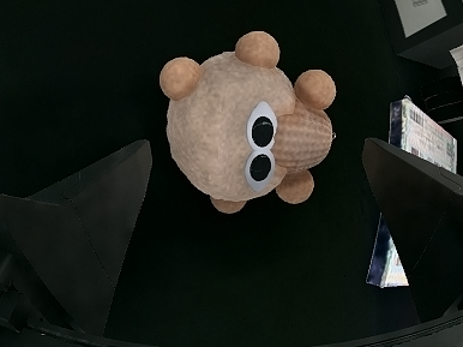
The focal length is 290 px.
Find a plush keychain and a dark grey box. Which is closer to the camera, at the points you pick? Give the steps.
Plush keychain: at (238, 147), depth: about 10.8 cm
Dark grey box: at (432, 3), depth: about 18.9 cm
Depths: 10.8 < 18.9
Closer to the camera: plush keychain
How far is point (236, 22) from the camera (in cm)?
17.3
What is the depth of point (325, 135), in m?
0.114
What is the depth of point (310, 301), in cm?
16.1
